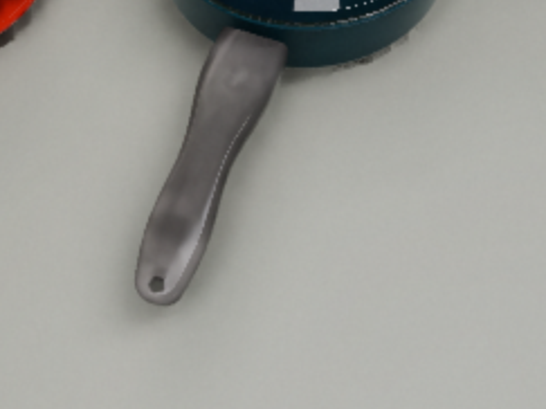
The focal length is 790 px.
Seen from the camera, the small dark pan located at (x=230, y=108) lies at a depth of 25.6 cm.
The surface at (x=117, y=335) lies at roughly 25.2 cm from the camera.
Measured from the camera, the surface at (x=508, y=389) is 25.0 cm away.
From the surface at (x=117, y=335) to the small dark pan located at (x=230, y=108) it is 8.3 cm.
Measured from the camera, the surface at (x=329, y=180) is 27.7 cm away.
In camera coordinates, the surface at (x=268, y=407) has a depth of 24.5 cm.
